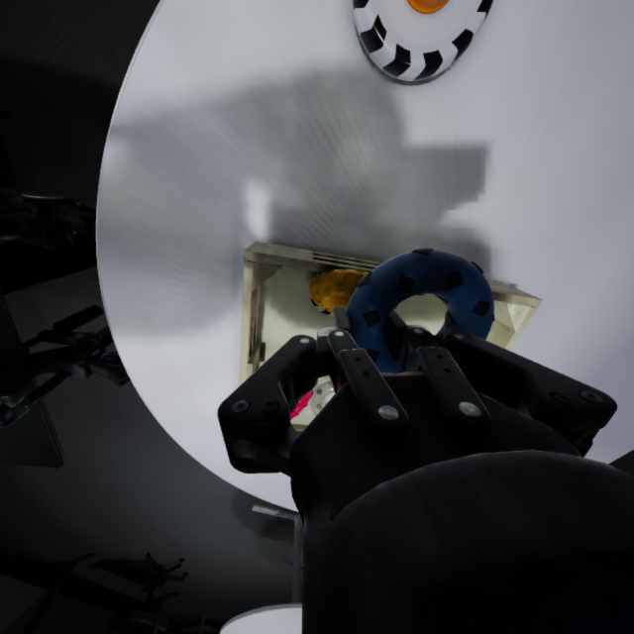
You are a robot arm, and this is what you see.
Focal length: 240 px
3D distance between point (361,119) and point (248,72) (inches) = 4.0
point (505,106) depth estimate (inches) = 8.5
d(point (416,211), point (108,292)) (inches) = 14.1
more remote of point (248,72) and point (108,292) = point (108,292)
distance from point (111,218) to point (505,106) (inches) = 15.4
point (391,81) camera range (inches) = 8.1
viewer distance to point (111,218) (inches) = 9.7
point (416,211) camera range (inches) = 9.9
